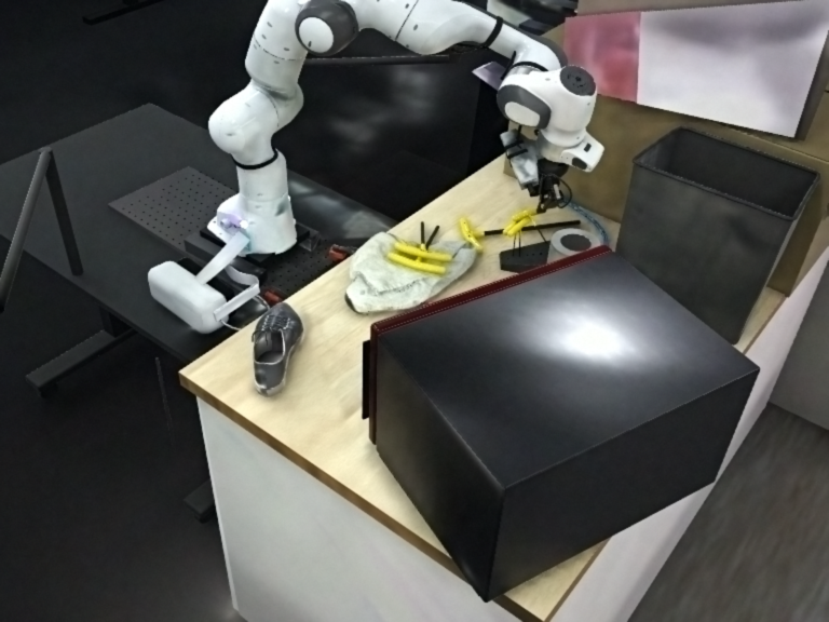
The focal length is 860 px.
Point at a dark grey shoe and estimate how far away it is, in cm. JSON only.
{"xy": [270, 336], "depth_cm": 161.9}
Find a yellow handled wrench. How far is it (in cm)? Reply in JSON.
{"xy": [420, 251], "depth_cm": 186.4}
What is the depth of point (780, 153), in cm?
172.5
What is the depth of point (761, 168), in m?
1.743
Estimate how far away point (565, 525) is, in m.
1.236
